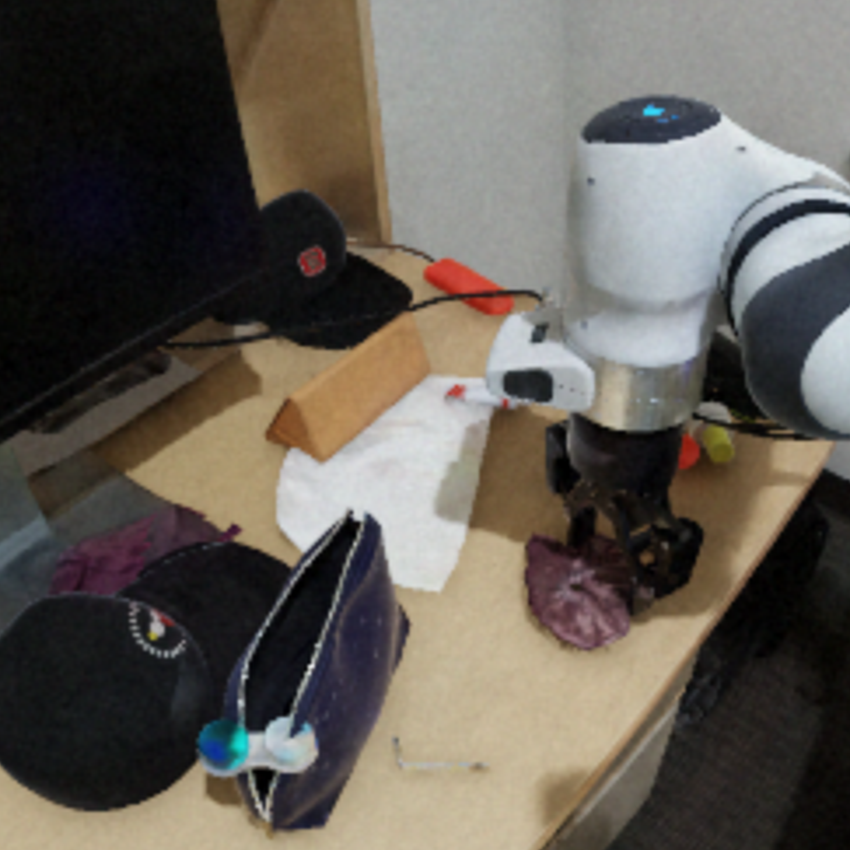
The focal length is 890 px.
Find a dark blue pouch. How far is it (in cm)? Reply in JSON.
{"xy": [316, 722], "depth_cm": 48.8}
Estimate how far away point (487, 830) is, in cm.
52.5
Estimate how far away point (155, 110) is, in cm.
53.5
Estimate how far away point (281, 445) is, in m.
0.797
